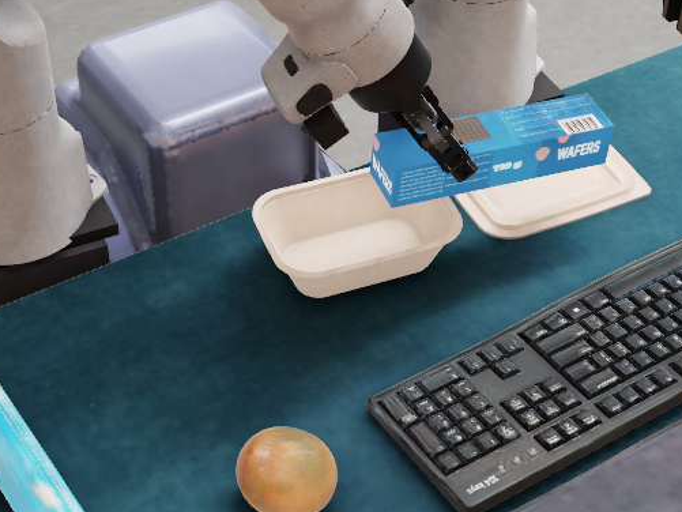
Taking the round orange-brown fruit at (289,474) as the closer one, how much farther is the beige food container at (341,252)?
[A] 0.56 m
[B] 1.17 m
[C] 0.13 m
[D] 0.27 m
-> D
The surface at (21,170) — depth?
[A] 1.29 m
[B] 2.08 m
[C] 0.50 m
[D] 0.80 m
-> A
Need depth of the black keyboard at (501,399) from the camera.
[A] 1.21 m
[B] 5.03 m
[C] 3.13 m
[D] 1.95 m
-> A
What's the depth to the surface at (323,63)?
[A] 2.05 m
[B] 1.13 m
[C] 0.63 m
[D] 3.70 m
-> B
Find the distance between the surface at (213,375) and the camera.
[A] 2.50 m
[B] 0.63 m
[C] 4.99 m
[D] 1.25 m
-> D
Estimate the distance from the camera to the surface at (25,110).
[A] 1.26 m
[B] 2.27 m
-> A
